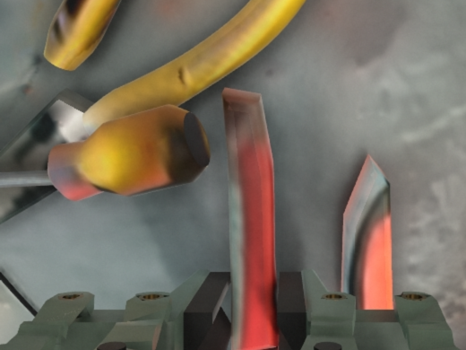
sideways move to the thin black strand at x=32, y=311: left by 8.5 cm
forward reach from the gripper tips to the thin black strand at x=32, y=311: 1.8 cm
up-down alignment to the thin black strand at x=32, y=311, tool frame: down by 0.8 cm
